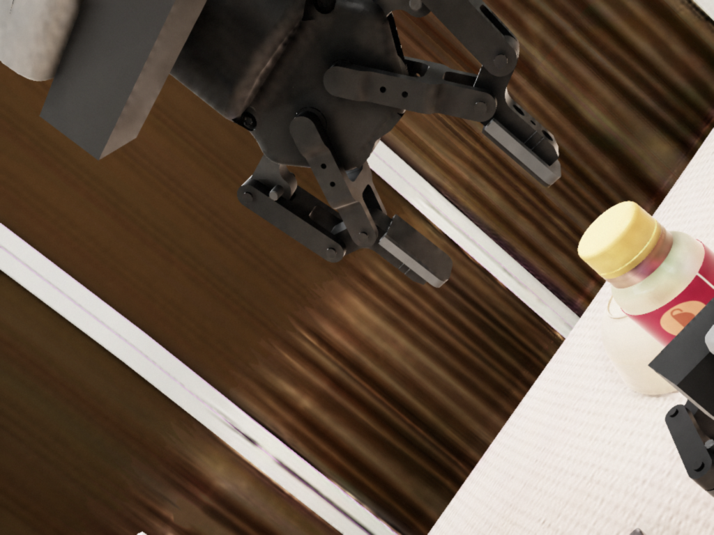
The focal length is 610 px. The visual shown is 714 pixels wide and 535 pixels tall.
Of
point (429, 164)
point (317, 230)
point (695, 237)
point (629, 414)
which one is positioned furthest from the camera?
point (429, 164)

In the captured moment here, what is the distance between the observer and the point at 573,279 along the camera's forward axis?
3.680ft

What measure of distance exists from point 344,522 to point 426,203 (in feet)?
1.801

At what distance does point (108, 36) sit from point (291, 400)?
835mm

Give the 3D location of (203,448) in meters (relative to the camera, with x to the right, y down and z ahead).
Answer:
(-0.233, 0.274, 0.920)

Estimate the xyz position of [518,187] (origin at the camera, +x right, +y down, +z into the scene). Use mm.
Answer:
(271, -135, 1021)

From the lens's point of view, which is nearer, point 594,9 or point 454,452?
point 594,9

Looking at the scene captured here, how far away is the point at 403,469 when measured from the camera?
3.391ft

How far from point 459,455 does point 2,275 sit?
787 mm

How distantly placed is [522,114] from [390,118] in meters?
0.054

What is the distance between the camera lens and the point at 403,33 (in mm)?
900

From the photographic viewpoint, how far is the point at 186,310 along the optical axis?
0.935 m

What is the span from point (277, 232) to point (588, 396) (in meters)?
0.579

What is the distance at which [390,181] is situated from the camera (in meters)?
1.049

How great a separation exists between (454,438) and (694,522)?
721mm

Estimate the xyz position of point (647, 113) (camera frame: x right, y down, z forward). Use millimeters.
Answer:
(417, -221, 874)

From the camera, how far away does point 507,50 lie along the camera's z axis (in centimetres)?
22.7

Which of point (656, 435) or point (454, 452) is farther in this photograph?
point (454, 452)

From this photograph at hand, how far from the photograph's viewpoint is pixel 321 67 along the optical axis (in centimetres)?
25.0

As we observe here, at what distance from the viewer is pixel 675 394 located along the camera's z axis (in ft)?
1.501

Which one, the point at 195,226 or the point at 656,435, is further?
the point at 195,226

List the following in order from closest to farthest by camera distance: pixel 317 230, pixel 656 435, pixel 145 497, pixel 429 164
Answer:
pixel 317 230
pixel 656 435
pixel 145 497
pixel 429 164

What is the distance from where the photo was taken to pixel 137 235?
3.037ft
